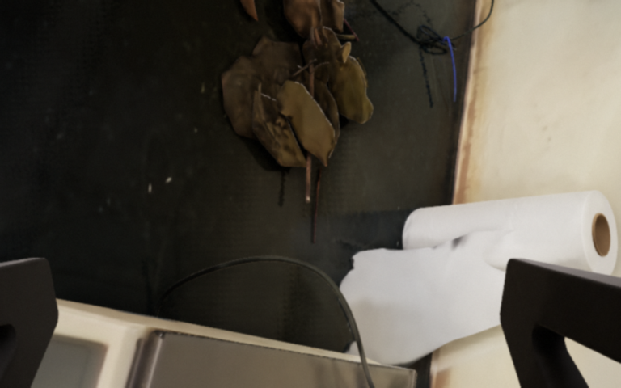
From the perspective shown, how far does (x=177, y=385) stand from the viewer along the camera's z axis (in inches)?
11.35

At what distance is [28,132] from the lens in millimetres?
339

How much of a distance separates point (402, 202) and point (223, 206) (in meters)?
0.23

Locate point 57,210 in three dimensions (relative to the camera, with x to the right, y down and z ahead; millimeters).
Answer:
(-166, 11, 347)

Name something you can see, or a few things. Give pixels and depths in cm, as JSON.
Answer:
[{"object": "dried leaf", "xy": [304, 116], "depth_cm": 46.6}]

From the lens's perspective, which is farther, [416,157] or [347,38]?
[416,157]

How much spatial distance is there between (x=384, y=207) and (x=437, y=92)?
186mm

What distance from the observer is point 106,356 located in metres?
0.28

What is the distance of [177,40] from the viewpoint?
0.42m

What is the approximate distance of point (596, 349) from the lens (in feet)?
0.24

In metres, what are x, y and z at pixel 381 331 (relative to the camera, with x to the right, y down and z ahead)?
(0.072, 0.139, 0.534)

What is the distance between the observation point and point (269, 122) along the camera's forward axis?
0.45 meters

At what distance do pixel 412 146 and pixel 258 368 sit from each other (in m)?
0.37

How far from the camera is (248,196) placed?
451mm

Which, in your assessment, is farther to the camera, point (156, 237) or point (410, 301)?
point (410, 301)

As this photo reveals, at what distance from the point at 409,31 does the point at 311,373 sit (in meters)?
0.44

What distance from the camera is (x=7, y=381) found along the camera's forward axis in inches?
3.51

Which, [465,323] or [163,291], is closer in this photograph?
[163,291]
